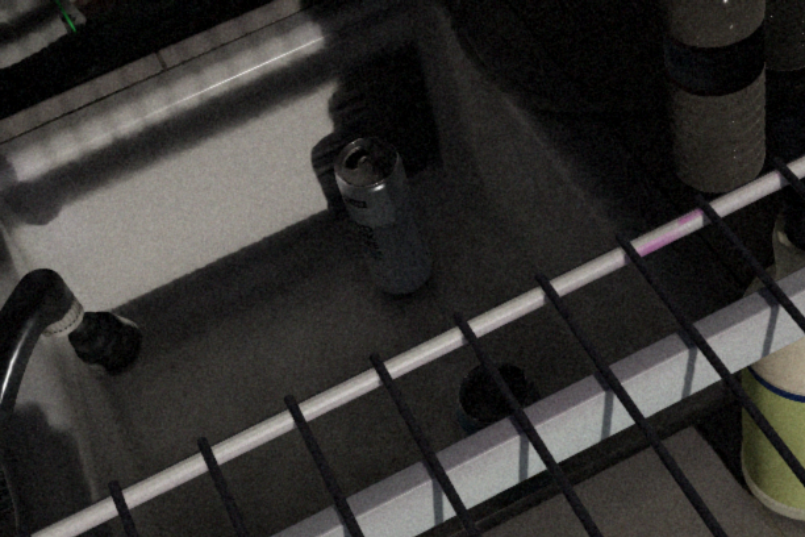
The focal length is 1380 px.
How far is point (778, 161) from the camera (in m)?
0.390
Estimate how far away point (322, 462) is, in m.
0.354
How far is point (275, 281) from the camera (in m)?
1.272
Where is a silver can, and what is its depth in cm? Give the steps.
Pixel: (361, 187)
Opposite edges: (352, 226), (414, 205)
Apparent size = sqrt((414 - 352)**2 + (226 - 205)**2) = 65 px
Physical size ~ 5.6 cm
Distance = focal length * physical size / apparent size = 1380 * 5.6 / 65 = 118.9 cm
